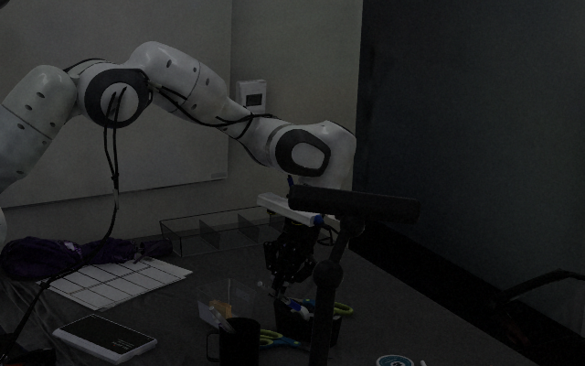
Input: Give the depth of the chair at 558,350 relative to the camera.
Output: Around 3.34 m.
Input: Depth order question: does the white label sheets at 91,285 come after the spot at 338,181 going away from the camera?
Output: yes
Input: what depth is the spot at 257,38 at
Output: The spot at 257,38 sits about 3.25 m away.
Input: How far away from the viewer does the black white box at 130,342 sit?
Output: 2.62 m, roughly.
